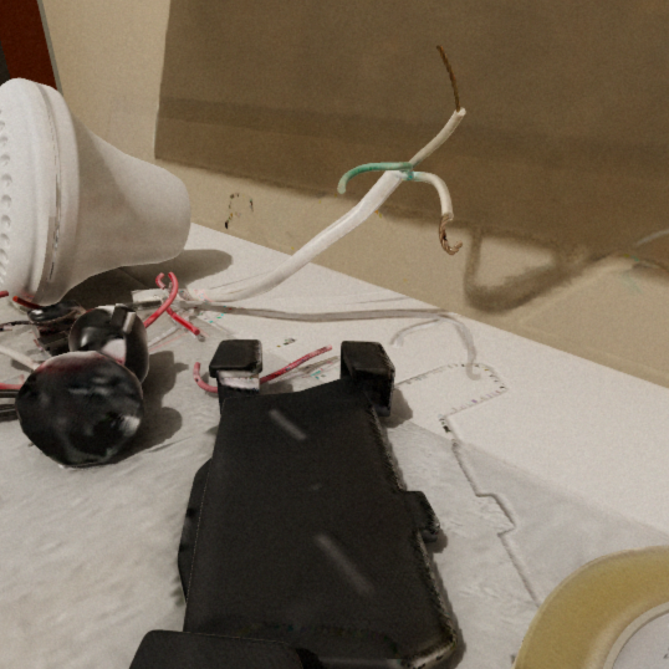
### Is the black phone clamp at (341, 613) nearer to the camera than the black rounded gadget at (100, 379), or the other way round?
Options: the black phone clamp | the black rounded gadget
the black phone clamp

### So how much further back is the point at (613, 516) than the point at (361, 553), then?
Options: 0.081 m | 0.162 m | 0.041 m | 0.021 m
0.041 m

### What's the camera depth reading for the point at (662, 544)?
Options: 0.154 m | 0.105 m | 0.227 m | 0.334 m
0.154 m

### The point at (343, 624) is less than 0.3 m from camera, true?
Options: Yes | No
Yes

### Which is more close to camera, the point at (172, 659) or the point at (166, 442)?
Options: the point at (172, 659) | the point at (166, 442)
the point at (172, 659)

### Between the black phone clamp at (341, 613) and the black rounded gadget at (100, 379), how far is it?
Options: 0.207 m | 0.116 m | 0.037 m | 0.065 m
0.116 m

